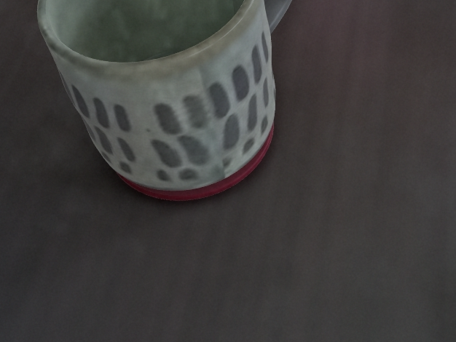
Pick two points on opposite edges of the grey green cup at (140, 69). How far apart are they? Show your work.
Actual size ≈ 9.3 cm
Edge pixels: (58, 69), (272, 69)
Size in pixels = 272 - 58 = 214 px
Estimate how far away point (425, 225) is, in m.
0.316
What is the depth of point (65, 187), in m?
0.356
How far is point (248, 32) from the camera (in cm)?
28.2
